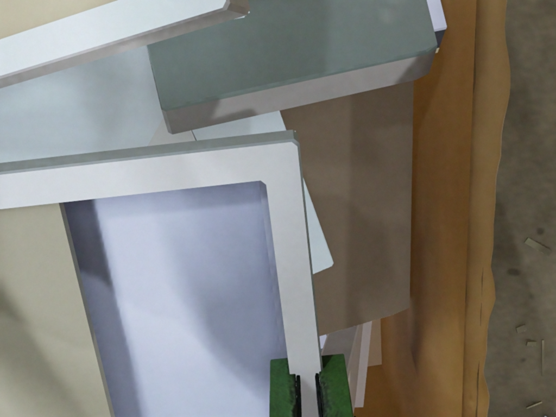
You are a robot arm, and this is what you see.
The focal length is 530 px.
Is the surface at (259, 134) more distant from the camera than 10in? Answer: no
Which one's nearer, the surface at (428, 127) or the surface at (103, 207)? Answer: Should be the surface at (103, 207).
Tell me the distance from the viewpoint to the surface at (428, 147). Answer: The camera is 8.6in from the surface at (428, 147).
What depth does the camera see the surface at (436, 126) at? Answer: Looks like 8.1in.
